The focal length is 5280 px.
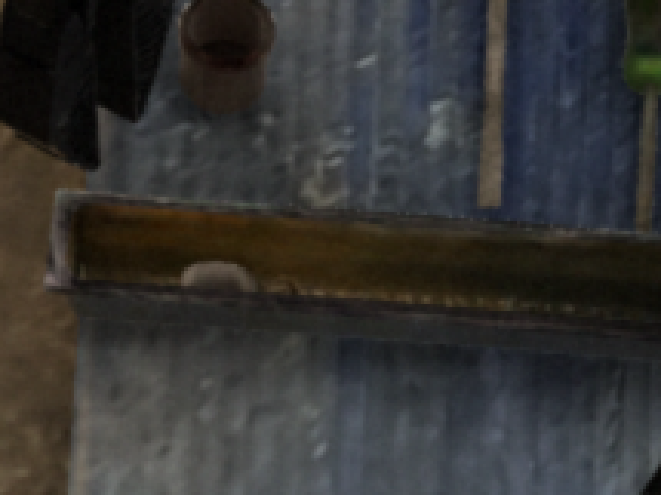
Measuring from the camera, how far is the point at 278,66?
6.529 feet

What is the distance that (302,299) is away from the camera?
1.89m

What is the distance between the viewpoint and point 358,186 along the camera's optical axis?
196.6 centimetres

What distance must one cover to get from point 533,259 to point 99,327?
0.524ft

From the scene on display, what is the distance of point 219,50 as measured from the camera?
6.486 feet

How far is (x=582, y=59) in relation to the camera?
2.00 metres

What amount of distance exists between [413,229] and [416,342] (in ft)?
0.14

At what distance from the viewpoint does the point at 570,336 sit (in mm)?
1897

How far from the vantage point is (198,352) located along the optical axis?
6.315ft

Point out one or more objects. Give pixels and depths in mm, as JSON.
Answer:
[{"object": "socket", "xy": [219, 84], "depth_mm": 1950}, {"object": "long narrow channel", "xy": [315, 296], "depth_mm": 1889}]

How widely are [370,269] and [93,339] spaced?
10.4 cm

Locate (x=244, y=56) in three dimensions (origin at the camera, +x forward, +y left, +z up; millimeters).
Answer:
(1940, 32, 70)

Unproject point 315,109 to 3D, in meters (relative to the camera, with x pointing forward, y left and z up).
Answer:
(1.981, 0.006, 0.052)

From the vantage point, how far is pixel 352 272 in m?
1.93
